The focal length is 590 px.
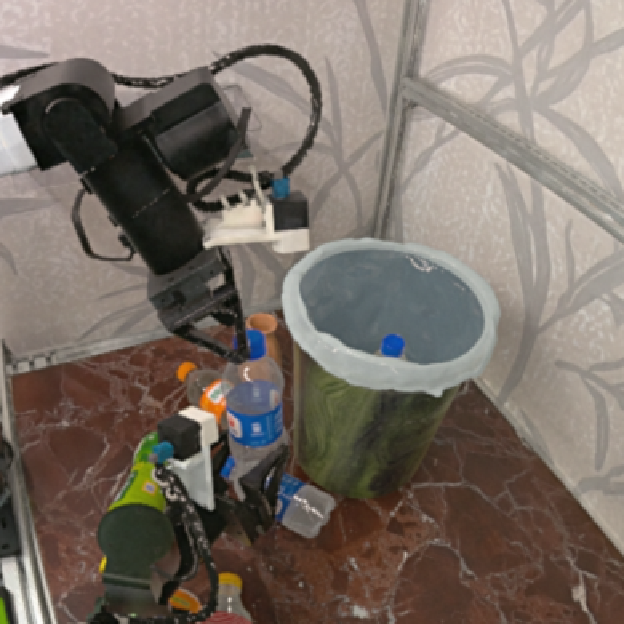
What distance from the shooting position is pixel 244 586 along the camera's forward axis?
2.089ft

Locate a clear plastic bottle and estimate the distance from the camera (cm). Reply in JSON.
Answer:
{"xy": [247, 392], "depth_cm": 53.2}

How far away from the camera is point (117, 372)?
883 millimetres

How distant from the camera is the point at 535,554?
0.697 meters

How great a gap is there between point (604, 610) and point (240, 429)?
1.749 ft

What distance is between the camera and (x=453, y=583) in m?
0.661

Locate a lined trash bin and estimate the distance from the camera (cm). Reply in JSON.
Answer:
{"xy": [346, 303], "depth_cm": 74.7}

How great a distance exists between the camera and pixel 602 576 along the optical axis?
26.34 inches

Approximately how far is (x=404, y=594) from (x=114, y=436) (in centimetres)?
44.9

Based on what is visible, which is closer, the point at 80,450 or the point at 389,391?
the point at 389,391

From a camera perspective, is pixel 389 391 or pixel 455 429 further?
pixel 455 429

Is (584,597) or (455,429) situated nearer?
(584,597)

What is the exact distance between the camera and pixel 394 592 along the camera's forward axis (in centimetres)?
64.7

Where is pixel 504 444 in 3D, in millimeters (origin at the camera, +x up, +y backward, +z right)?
(-199, -842, 294)

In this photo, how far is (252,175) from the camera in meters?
0.462

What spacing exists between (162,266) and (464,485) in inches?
21.35

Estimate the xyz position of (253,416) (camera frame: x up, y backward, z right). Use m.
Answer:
(-0.099, -0.545, -0.055)

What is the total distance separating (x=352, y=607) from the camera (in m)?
0.629

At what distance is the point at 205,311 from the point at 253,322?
38.2 centimetres
